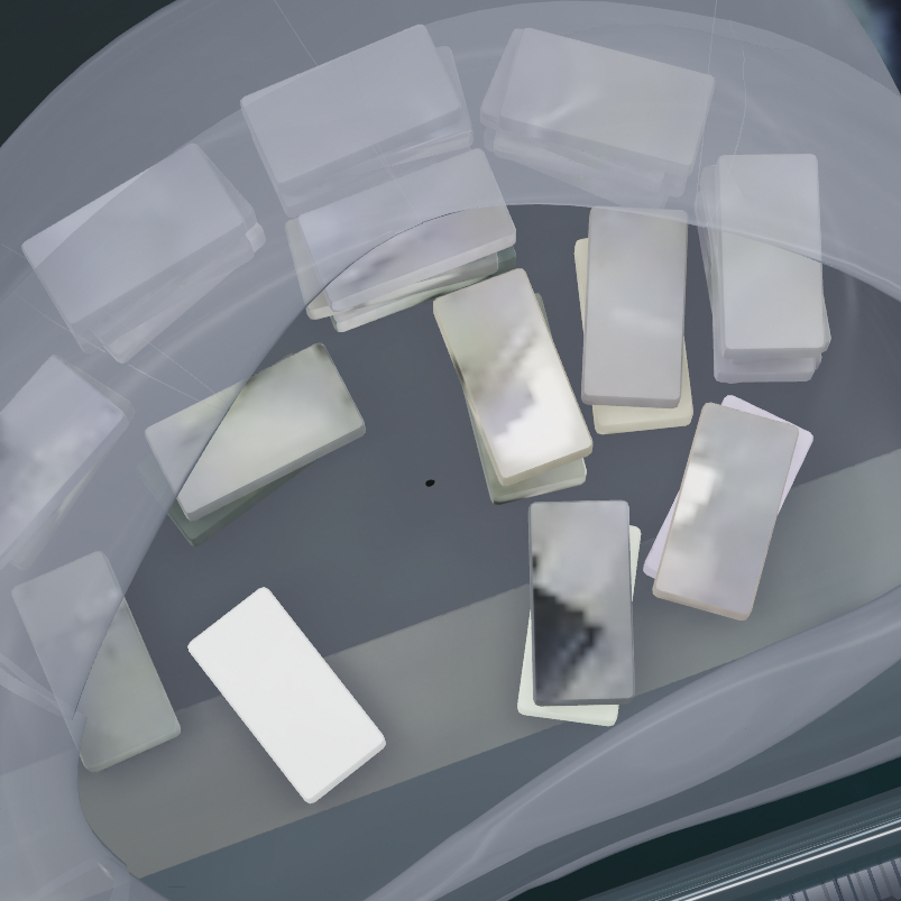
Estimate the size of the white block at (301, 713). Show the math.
Physical size ≈ 5.9 cm
Opposite edges: (225, 615), (349, 775)
Size in the image = √((349 − 225)² + (775 − 615)²) = 202 px
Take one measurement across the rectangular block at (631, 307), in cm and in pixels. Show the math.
Physical size ≈ 2.9 cm
Opposite edges: (585, 306), (684, 310)
Size in the image = √((684 − 585)² + (310 − 306)²) = 99 px
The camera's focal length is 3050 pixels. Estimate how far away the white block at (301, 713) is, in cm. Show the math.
Depth = focal length × physical size ÷ size in the image = 3050 × 5.9 ÷ 202 = 89.1 cm
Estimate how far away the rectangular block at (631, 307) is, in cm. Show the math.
Depth = focal length × physical size ÷ size in the image = 3050 × 2.9 ÷ 99 = 89.3 cm
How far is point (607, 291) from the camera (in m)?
0.902
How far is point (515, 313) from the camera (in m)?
0.900
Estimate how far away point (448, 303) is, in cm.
90.0
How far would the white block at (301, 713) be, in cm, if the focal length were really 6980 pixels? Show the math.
Depth = focal length × physical size ÷ size in the image = 6980 × 5.9 ÷ 202 = 203.9 cm
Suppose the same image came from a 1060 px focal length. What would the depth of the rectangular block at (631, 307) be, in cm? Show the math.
Depth = focal length × physical size ÷ size in the image = 1060 × 2.9 ÷ 99 = 31.1 cm
